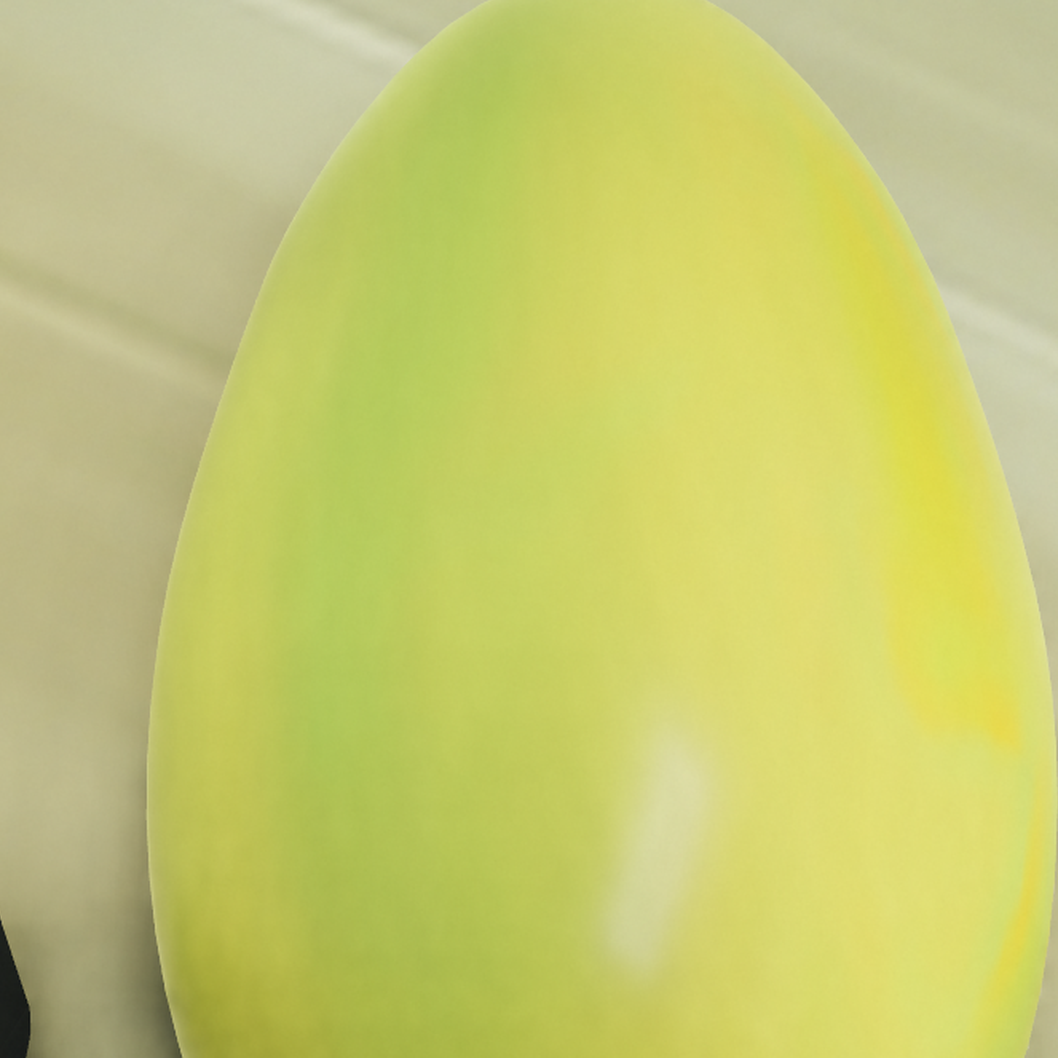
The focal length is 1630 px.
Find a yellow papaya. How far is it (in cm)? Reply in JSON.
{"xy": [754, 642], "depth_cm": 9.4}
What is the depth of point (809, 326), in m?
0.108
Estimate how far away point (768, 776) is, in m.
0.092
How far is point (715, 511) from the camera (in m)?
0.097
